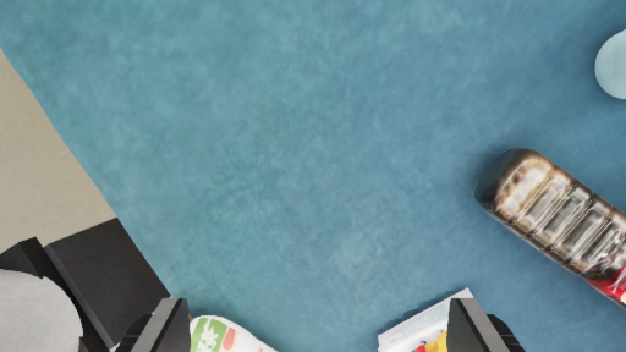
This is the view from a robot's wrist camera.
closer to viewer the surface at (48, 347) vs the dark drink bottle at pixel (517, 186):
dark drink bottle at pixel (517, 186)
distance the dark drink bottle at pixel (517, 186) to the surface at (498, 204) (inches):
0.9
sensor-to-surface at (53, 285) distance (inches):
18.9
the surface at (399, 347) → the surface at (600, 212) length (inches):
8.5
